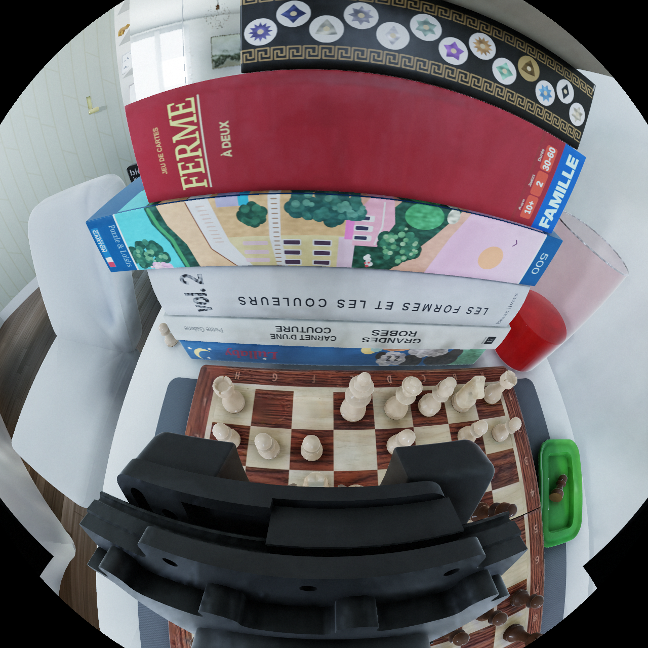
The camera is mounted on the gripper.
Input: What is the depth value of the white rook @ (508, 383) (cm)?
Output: Somewhere near 16.5 cm.
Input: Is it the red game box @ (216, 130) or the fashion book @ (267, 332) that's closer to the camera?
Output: The red game box is closest.
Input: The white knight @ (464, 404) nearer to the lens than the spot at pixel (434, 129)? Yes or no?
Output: no
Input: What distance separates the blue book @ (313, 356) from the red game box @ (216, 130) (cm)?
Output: I get 18.8 cm.
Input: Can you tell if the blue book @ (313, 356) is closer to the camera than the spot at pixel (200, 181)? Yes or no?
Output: no
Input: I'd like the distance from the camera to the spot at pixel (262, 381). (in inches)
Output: Depth: 7.8 in.
